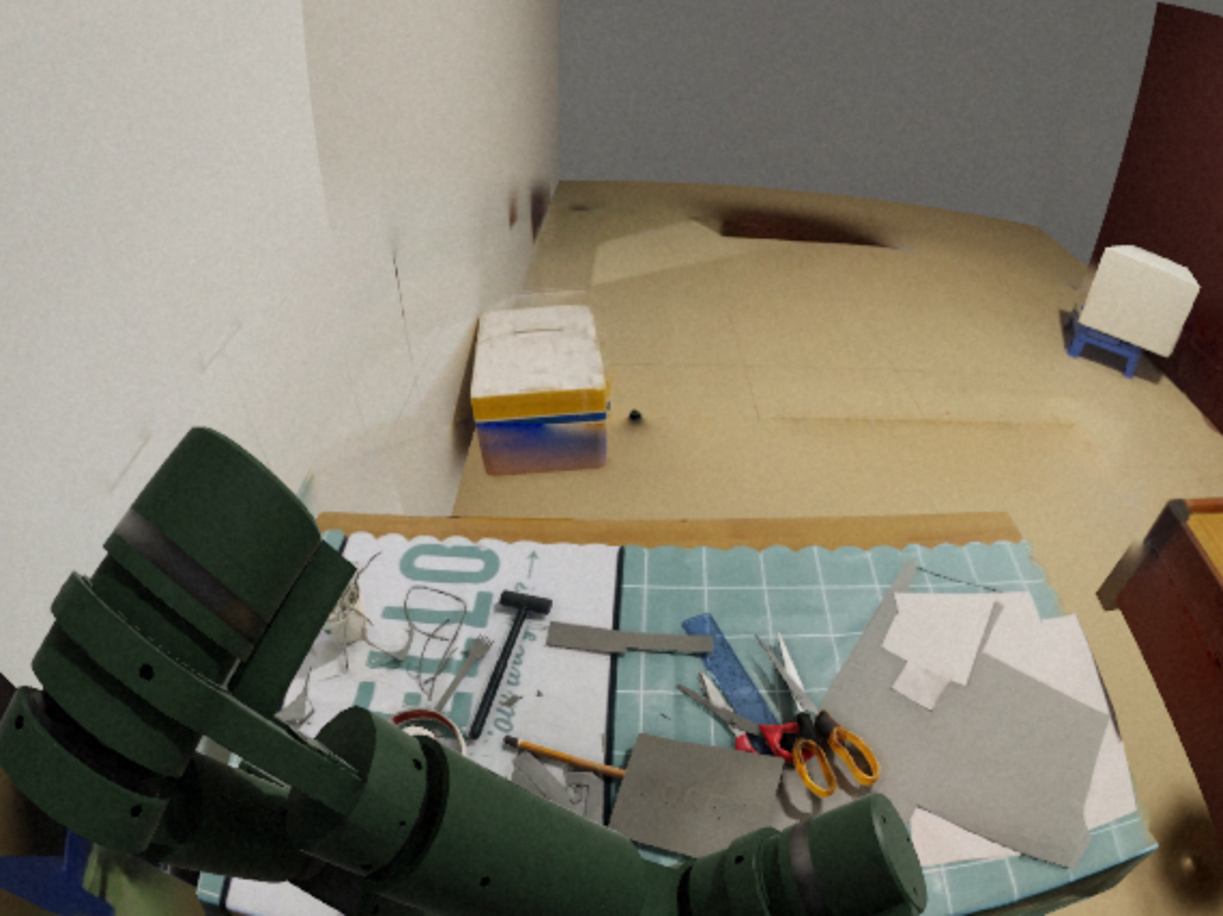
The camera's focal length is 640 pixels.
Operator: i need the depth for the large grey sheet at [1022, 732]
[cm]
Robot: 51.5 cm
